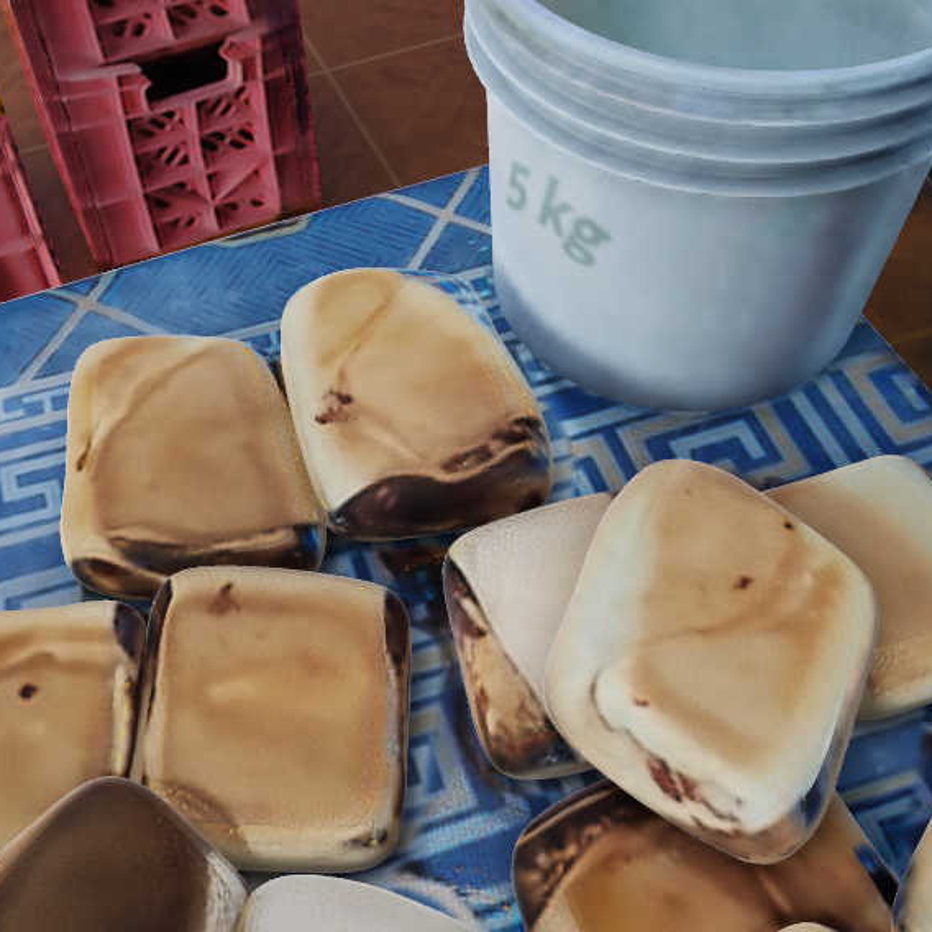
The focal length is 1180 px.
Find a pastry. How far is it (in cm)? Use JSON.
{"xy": [243, 489], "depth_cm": 47.2}
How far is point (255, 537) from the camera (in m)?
0.461
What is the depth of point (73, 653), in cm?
42.8
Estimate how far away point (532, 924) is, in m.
0.371
